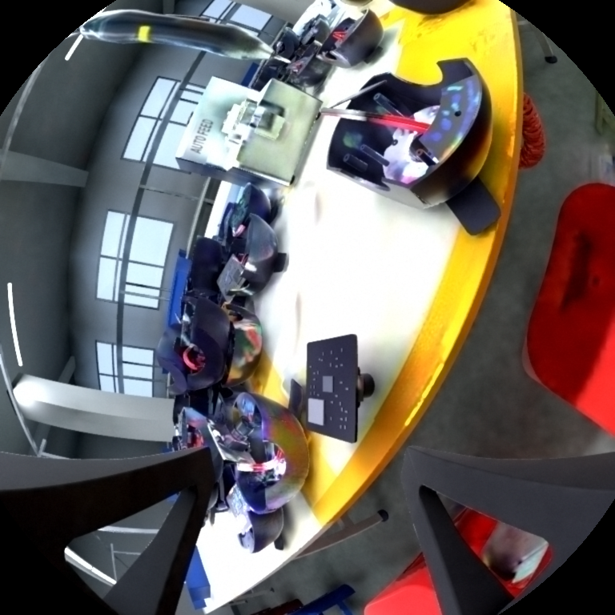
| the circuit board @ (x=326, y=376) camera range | 12.3 centimeters. |
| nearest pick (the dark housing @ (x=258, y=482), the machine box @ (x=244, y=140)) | The dark housing. |
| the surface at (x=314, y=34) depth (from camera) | 27.8 centimeters. |
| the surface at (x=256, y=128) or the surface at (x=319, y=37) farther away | The surface at (x=319, y=37). |
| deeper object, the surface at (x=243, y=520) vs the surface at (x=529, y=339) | The surface at (x=529, y=339). |
